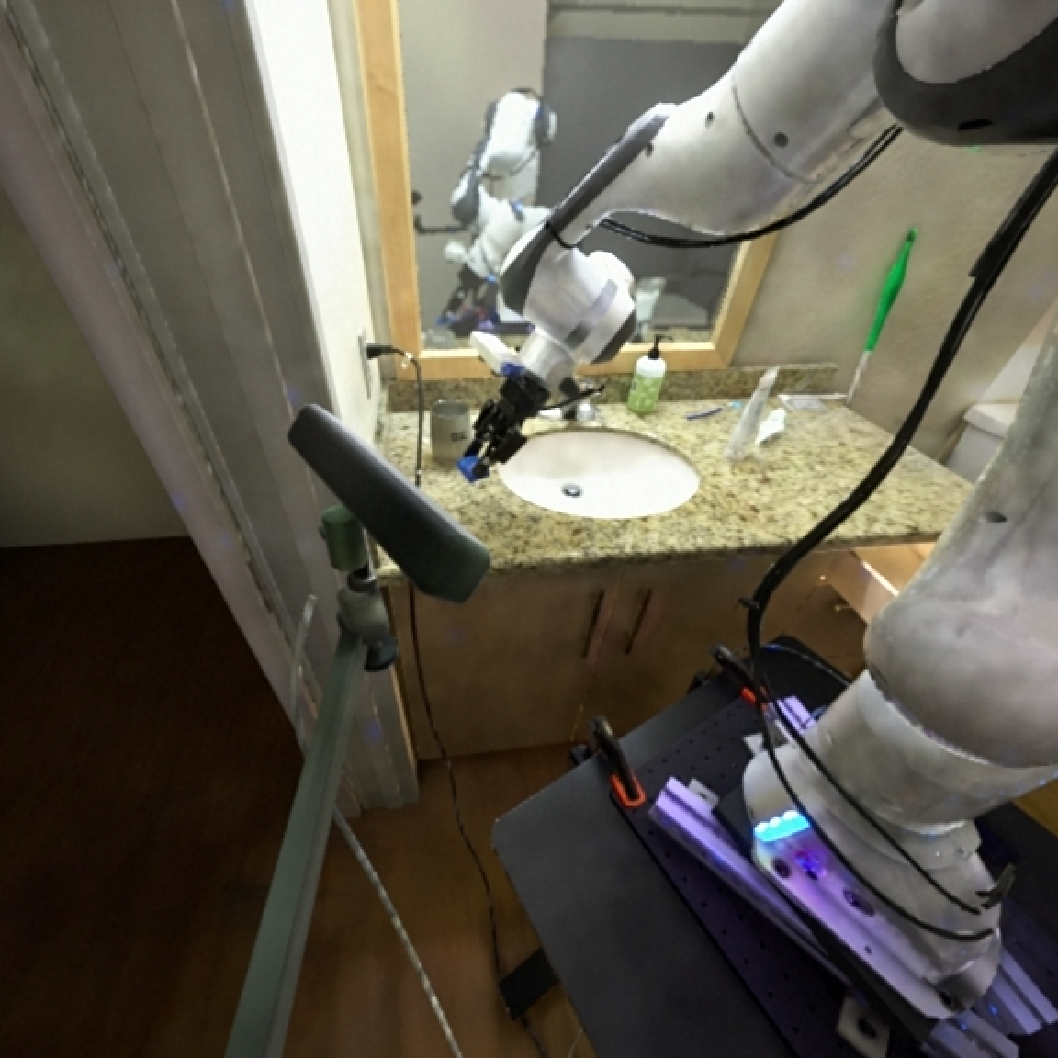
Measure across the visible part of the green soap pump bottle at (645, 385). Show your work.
True span ≈ 12.6 cm
Edges: (638, 414), (651, 362)
Apparent span = √((651 − 638)² + (414 − 362)²) = 54 px
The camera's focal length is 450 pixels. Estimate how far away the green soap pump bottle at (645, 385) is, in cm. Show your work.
Distance from the camera = focal length × true span ÷ apparent span = 450 × 12.6 ÷ 54 = 105.0 cm
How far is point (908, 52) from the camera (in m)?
0.209
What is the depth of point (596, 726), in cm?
59.9
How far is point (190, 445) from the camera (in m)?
0.468
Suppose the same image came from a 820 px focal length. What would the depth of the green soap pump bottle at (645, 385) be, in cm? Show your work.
Distance from the camera = focal length × true span ÷ apparent span = 820 × 12.6 ÷ 54 = 191.3 cm
